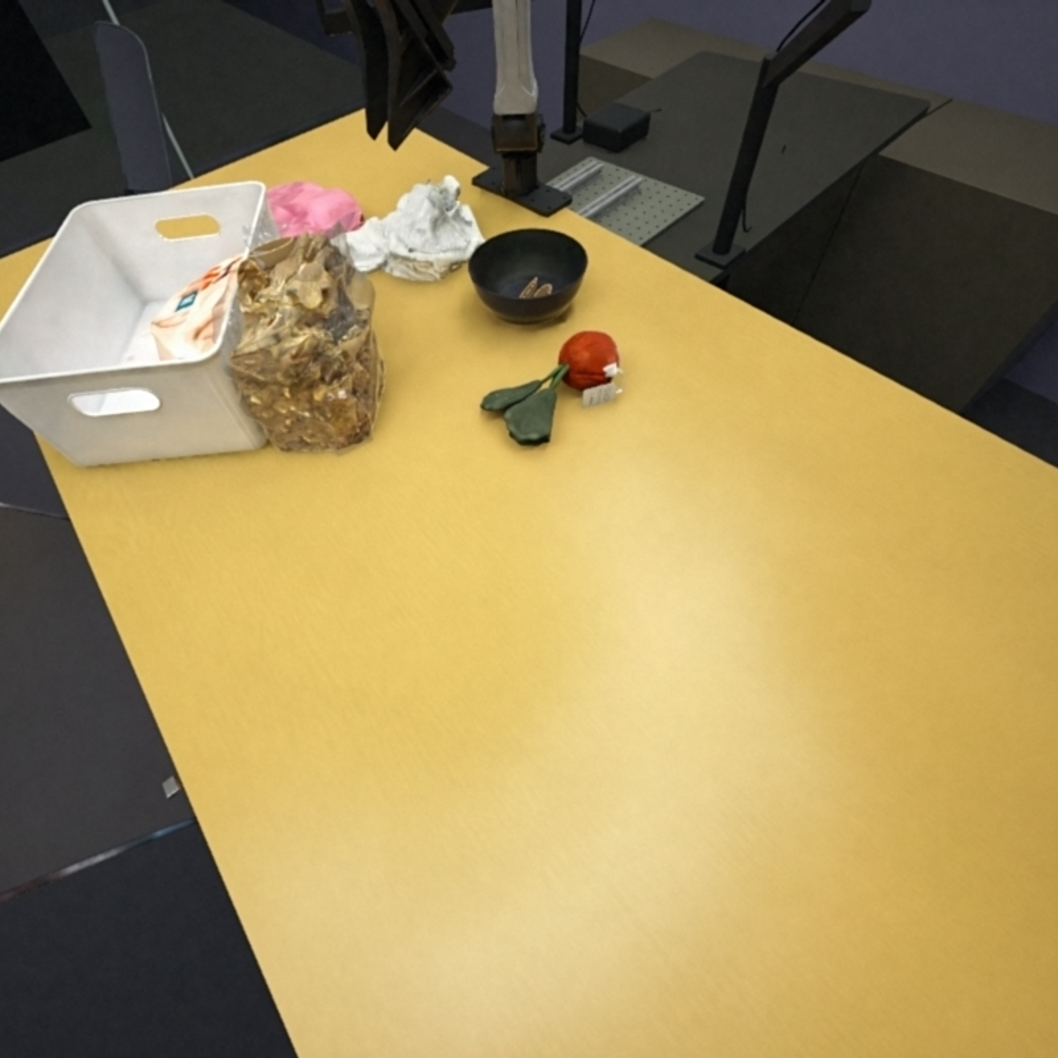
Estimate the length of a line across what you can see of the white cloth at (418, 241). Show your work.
Actual size ≈ 13.9 cm
Edge pixels: (396, 208), (443, 278)
Apparent size = √((443 - 396)² + (278 - 208)²) = 84 px
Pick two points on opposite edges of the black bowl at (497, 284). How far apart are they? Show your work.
Actual size ≈ 16.5 cm
Edge pixels: (469, 276), (584, 276)
Apparent size = 584 - 469 = 115 px
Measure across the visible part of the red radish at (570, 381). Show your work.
Actual size ≈ 17.1 cm
Edge pixels: (506, 426), (617, 350)
Apparent size = √((617 - 506)² + (426 - 350)²) = 135 px
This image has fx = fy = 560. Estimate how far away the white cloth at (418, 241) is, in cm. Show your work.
Distance = focal length × actual size / apparent size = 560 × 13.9 / 84 = 92.7 cm
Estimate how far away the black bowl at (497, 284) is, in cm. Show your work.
Distance = focal length × actual size / apparent size = 560 × 16.5 / 115 = 80.3 cm
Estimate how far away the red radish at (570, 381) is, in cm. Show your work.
Distance = focal length × actual size / apparent size = 560 × 17.1 / 135 = 70.9 cm
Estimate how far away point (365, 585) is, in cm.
61.8
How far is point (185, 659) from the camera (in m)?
0.589
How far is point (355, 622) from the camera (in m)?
0.595
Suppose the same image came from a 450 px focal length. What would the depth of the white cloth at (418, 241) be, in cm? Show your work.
Distance = focal length × actual size / apparent size = 450 × 13.9 / 84 = 74.5 cm
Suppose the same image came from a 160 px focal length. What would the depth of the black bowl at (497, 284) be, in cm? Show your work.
Distance = focal length × actual size / apparent size = 160 × 16.5 / 115 = 23.0 cm
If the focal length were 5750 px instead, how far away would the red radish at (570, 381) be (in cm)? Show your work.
Distance = focal length × actual size / apparent size = 5750 × 17.1 / 135 = 728.3 cm
